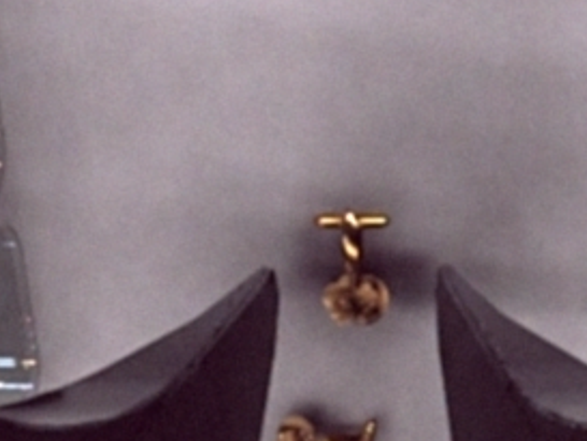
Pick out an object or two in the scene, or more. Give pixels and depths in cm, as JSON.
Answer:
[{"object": "gold cufflink", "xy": [355, 289], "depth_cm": 15.2}]

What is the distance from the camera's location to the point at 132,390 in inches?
3.26

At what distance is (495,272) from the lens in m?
0.156

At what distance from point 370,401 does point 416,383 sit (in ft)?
0.043

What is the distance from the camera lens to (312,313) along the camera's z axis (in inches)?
6.60

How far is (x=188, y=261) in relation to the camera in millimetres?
165

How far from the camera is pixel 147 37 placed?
13.9 cm

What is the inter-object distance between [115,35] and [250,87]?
0.096ft

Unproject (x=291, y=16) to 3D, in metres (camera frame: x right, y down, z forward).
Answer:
(0.000, -0.041, 0.133)

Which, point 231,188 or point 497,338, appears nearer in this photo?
point 497,338

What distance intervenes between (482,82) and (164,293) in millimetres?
91

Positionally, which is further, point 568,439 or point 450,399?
point 450,399

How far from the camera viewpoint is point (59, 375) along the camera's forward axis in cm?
18.6

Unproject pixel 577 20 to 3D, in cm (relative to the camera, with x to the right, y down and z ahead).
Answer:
(5.7, -4.0, 12.6)

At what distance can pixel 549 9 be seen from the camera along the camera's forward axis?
0.412 ft

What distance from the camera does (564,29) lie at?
0.127m

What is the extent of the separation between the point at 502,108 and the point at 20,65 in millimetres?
102
